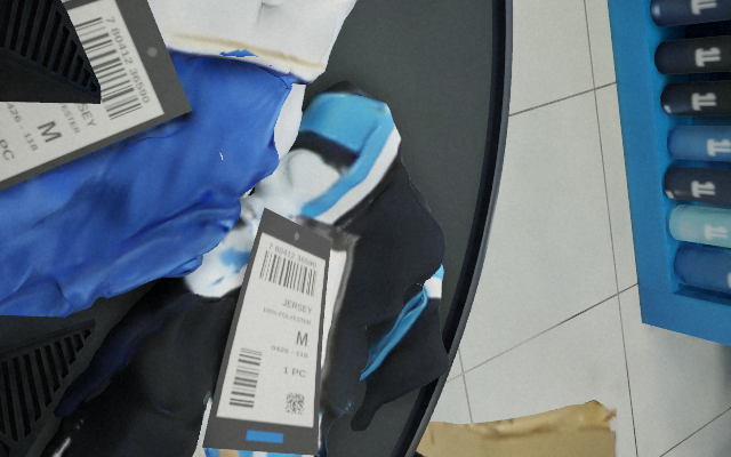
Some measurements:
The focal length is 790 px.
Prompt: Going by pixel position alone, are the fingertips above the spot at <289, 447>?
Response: yes

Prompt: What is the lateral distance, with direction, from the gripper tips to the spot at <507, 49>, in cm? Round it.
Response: right 15

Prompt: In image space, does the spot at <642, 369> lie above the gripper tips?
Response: no

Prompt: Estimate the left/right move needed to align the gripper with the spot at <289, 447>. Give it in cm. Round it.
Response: right 4

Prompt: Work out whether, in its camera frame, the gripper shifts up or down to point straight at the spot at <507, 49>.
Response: up

